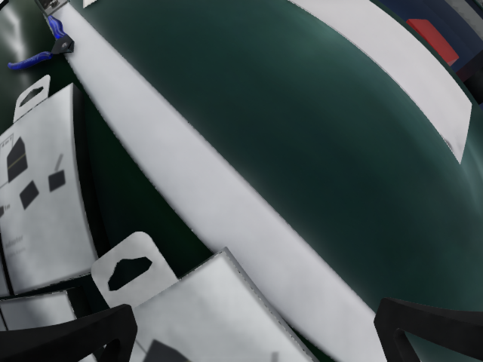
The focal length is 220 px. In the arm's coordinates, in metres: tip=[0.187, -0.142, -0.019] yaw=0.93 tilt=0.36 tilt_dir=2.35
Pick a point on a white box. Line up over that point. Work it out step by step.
White box: pixel (38, 147)
Spot straight below the gripper: (254, 309)
Gap right in the picture ≈ -0.146 m
Gap up in the picture ≈ 0.083 m
Picture right, in the arm's axes = (cos(yaw), sin(yaw)) = (cos(0.93), sin(0.93)) = (0.598, 0.802)
Picture up, in the arm's axes = (-sin(yaw), cos(yaw)) = (-0.802, 0.598)
Move = gap right * picture right + gap up * picture up = -0.146 * (0.598, 0.802) + 0.083 * (-0.802, 0.598) = (-0.154, -0.067) m
New position = tip + move = (0.187, -0.142) + (-0.154, -0.067) = (0.033, -0.209) m
Length of the move = sqrt((-0.154)^2 + (-0.067)^2) = 0.168 m
Lined up before the move (within 0.02 m)? 0.168 >= 0.02, so no
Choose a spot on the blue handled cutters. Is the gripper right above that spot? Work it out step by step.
Blue handled cutters: pixel (68, 44)
Spot straight below the gripper: (254, 309)
Gap right in the picture ≈ -0.169 m
Gap up in the picture ≈ 0.193 m
Picture right, in the arm's axes = (cos(yaw), sin(yaw)) = (cos(0.93), sin(0.93)) = (0.598, 0.802)
Picture up, in the arm's axes = (-sin(yaw), cos(yaw)) = (-0.802, 0.598)
Move = gap right * picture right + gap up * picture up = -0.169 * (0.598, 0.802) + 0.193 * (-0.802, 0.598) = (-0.256, -0.020) m
New position = tip + move = (0.187, -0.142) + (-0.256, -0.020) = (-0.069, -0.162) m
Length of the move = sqrt((-0.256)^2 + (-0.020)^2) = 0.257 m
Lined up (within 0.02 m)? 0.257 >= 0.02, so no
